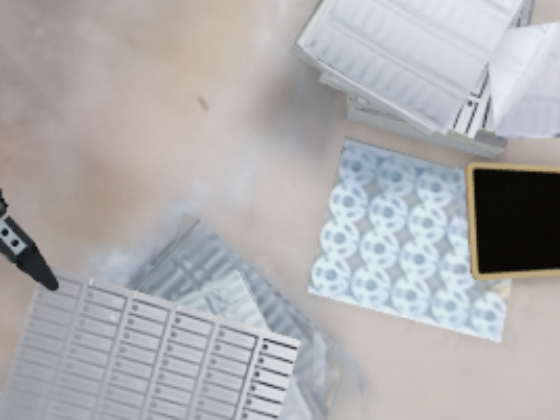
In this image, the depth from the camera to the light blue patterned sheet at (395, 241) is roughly 124.7 cm.
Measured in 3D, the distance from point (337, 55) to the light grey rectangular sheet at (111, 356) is 26.6 cm.
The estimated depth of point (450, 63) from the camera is 116.3 cm.
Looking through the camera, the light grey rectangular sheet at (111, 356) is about 112.8 cm away.
